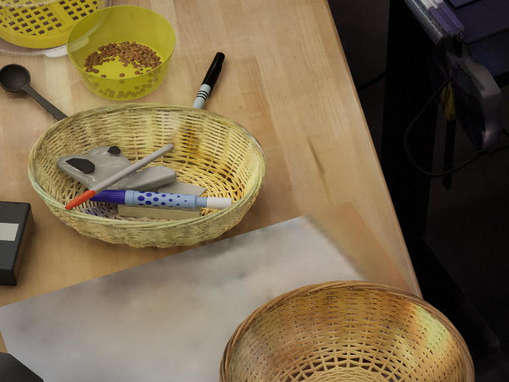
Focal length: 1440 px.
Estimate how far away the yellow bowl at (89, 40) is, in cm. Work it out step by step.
Actual span ≈ 11.6 cm
Edge pixels: (67, 53), (172, 53)
Span in the image = 172 - 67 = 105 px
Distance from the camera = focal length × actual span / span in the image = 1440 × 11.6 / 105 = 159.1 cm
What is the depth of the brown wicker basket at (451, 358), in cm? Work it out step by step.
Actual span ≈ 20.1 cm
Edge pixels: (234, 331), (458, 331)
Span in the image = 458 - 234 = 224 px
Distance from the camera = focal length × actual span / span in the image = 1440 × 20.1 / 224 = 129.2 cm
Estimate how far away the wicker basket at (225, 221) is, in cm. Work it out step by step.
Actual span ≈ 23.4 cm
Edge pixels: (28, 175), (264, 175)
Span in the image = 264 - 28 = 236 px
Distance from the camera = focal length × actual span / span in the image = 1440 × 23.4 / 236 = 142.8 cm
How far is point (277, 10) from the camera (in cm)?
167.8
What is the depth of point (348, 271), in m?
1.417
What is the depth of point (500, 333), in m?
2.508
